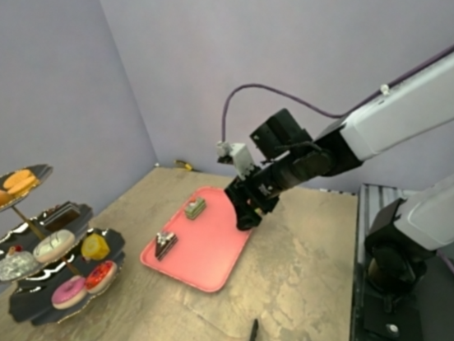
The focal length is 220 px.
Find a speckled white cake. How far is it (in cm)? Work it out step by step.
Location: (26, 263)
Edges: (9, 250), (21, 275)
Span in the image = sqrt((21 - 9)^2 + (275 - 250)^2) = 28 px
True span: about 4.5 cm
Depth = focal length * true span / span in the image = 220 * 4.5 / 28 = 35.4 cm
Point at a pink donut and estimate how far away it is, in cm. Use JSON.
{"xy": [74, 292], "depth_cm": 43.5}
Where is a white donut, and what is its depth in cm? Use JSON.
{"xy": [58, 240], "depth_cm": 38.4}
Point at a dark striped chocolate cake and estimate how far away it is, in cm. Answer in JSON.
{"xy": [58, 222], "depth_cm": 45.6}
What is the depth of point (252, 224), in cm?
45.4
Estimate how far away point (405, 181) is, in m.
0.54
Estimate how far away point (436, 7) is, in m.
0.36
